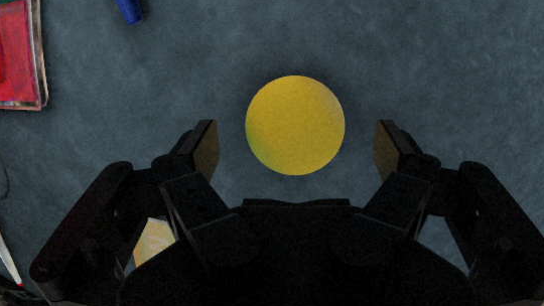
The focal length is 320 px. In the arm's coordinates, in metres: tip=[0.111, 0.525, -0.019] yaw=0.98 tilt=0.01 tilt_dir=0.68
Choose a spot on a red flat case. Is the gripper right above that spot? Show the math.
Red flat case: at (11, 34)
Spot straight below the gripper: (295, 107)
Offset right in the picture ≈ -0.193 m
Offset up in the picture ≈ 0.064 m
Picture right, in the arm's axes = (cos(yaw), sin(yaw)) = (cos(0.98), sin(0.98)) = (0.557, 0.830)
Picture up, in the arm's axes = (-sin(yaw), cos(yaw)) = (-0.830, 0.557)
Move = offset right · picture right + offset up · picture up = -0.193 · (0.557, 0.830) + 0.064 · (-0.830, 0.557) = (-0.161, -0.125) m
New position = tip + move = (0.111, 0.525) + (-0.161, -0.125) = (-0.050, 0.400) m
Distance to move = √((-0.161)² + (-0.125)²) = 0.204 m
Lined up (within 0.02 m)? 0.204 ≥ 0.02, so no
